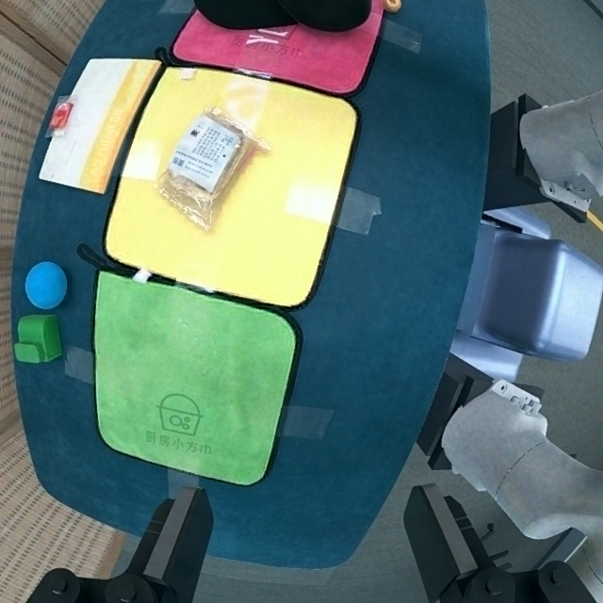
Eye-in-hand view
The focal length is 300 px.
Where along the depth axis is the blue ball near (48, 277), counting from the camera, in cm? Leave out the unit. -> 28.3
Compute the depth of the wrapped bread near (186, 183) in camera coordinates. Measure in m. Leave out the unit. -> 0.293
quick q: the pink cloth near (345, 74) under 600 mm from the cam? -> Yes.
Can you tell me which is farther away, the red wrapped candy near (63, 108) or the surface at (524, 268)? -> surface at (524, 268)
